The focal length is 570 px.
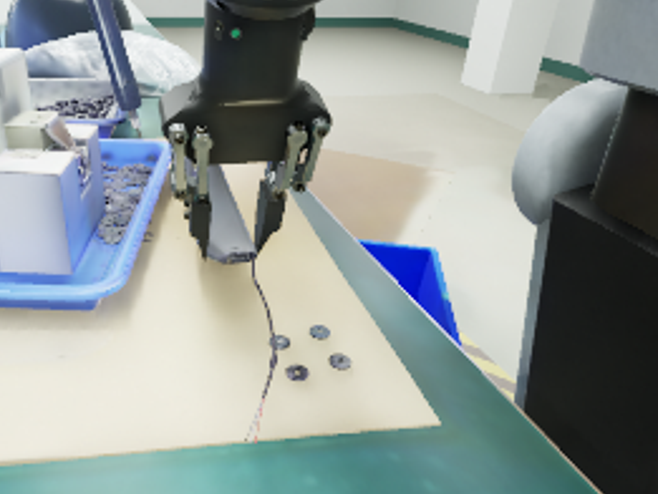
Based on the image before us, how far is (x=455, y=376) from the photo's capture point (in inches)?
15.18

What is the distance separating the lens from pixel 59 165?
0.399 metres

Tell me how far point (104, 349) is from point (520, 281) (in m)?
1.947

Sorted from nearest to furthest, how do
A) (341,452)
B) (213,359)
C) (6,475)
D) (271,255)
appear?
(6,475) < (341,452) < (213,359) < (271,255)

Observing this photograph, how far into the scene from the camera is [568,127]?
0.507m

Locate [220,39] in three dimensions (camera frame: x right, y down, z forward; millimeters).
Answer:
(-51, -95, 259)

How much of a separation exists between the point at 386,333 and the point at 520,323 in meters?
1.570

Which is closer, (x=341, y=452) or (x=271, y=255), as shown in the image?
(x=341, y=452)

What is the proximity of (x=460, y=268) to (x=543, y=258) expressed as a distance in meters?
1.630

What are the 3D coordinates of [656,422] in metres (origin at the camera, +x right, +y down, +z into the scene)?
(0.241, 0.133, 0.471)

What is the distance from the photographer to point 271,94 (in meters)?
0.280

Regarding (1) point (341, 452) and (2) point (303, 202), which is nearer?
(1) point (341, 452)

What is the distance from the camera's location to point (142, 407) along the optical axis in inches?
12.50

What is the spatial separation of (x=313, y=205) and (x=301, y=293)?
0.182m

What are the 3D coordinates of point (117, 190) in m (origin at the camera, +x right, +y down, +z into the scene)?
(-0.224, -0.060, 0.575)

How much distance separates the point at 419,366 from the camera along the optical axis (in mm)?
390

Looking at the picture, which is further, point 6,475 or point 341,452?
point 341,452

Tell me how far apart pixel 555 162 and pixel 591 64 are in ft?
0.319

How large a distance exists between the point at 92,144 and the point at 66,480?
11.84 inches

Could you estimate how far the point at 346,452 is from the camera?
1.029ft

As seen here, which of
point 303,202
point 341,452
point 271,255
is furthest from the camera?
point 303,202

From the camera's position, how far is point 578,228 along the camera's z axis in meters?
0.493

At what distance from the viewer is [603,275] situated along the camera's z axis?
48.1 centimetres
